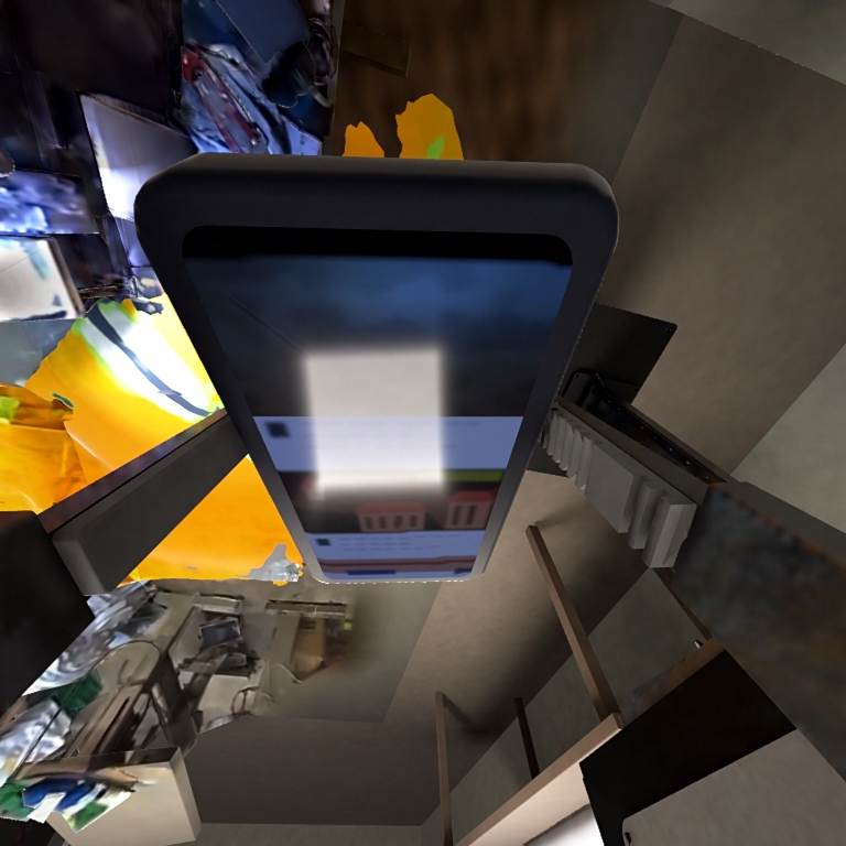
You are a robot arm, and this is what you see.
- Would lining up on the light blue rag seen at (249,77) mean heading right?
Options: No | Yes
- No
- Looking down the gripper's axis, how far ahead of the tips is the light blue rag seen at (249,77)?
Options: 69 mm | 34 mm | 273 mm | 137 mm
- 273 mm
